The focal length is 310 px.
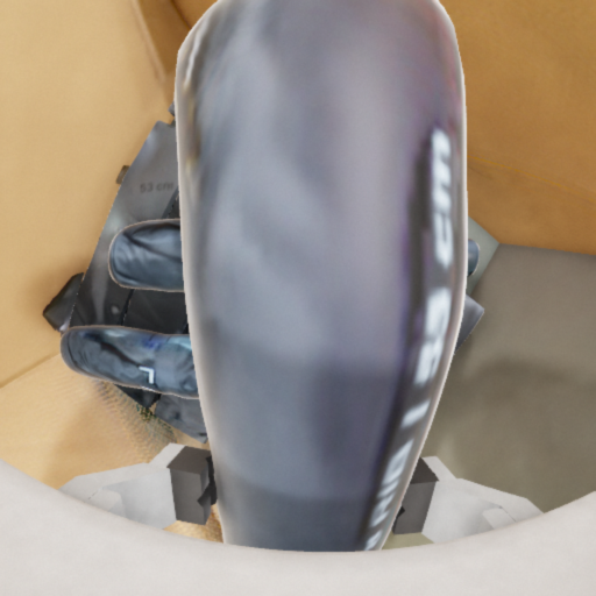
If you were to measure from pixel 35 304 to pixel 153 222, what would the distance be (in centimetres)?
13.9

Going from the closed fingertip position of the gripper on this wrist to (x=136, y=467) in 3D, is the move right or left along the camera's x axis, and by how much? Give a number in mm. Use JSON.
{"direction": "left", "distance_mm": 41}

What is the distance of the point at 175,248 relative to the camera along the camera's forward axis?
195 millimetres

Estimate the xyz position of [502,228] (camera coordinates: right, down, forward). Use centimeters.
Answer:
(19.1, -6.5, 23.6)

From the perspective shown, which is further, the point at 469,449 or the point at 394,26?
the point at 469,449

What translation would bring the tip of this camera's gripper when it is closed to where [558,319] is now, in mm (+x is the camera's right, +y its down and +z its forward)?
(182, -39, 79)

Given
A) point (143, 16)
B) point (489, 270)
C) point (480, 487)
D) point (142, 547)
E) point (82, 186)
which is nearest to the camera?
point (142, 547)

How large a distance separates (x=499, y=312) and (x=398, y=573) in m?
0.262

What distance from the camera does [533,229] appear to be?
19.1 centimetres

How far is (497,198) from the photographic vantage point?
0.634 ft

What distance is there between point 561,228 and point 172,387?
0.311m

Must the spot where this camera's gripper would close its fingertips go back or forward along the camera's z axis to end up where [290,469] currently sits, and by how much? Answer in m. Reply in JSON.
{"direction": "back", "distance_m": 0.035}

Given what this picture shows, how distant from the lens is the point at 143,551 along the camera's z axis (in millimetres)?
26

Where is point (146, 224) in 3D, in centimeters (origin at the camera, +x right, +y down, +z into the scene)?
(-11.6, -5.6, 20.8)

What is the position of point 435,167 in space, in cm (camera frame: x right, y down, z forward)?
(1.9, -1.8, 3.7)

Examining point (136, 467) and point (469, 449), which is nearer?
point (136, 467)

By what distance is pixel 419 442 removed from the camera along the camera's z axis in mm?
52

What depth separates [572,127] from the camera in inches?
3.11

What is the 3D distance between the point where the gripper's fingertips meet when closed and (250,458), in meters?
0.041

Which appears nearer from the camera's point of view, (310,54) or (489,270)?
(310,54)

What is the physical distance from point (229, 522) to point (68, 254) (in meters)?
0.263

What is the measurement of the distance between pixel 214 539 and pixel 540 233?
376 millimetres

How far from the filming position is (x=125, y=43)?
0.132m

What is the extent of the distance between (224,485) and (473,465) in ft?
0.614

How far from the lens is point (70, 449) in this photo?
0.632 feet

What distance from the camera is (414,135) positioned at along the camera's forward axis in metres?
0.034

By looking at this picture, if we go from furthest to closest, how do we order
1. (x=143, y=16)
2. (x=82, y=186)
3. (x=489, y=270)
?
(x=489, y=270) → (x=82, y=186) → (x=143, y=16)
